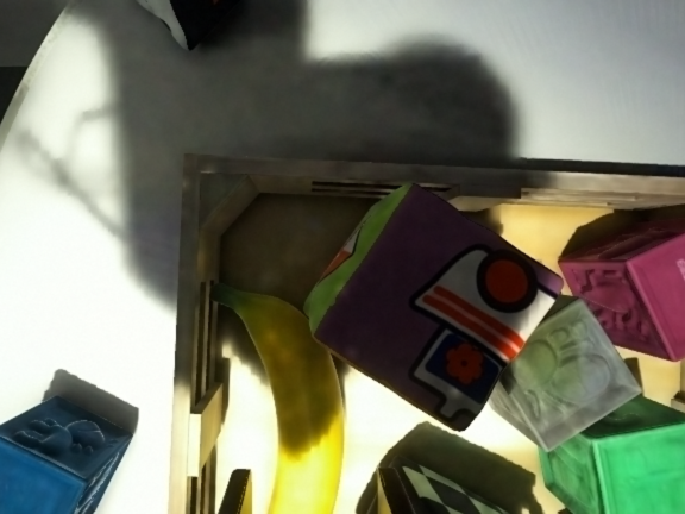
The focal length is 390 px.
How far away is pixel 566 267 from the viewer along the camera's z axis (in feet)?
0.807

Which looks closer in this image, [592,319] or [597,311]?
[592,319]

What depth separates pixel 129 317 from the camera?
0.753ft

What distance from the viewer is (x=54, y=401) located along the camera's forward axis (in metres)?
0.218

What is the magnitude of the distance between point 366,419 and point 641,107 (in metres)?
0.256

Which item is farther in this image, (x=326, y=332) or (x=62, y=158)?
(x=62, y=158)

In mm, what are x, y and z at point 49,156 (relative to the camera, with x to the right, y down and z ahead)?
(-181, -62, 226)

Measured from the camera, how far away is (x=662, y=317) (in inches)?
7.96

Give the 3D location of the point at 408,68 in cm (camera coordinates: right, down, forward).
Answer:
(4.0, -11.7, 24.8)

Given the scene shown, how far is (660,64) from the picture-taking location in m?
0.263

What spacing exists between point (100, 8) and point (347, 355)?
255 millimetres

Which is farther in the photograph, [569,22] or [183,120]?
[569,22]

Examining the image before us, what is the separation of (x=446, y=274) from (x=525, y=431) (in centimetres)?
10.8

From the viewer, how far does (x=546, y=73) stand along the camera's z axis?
0.256 m

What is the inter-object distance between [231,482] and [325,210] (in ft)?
0.498

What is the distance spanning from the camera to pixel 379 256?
160 millimetres

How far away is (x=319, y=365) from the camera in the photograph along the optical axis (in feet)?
0.669
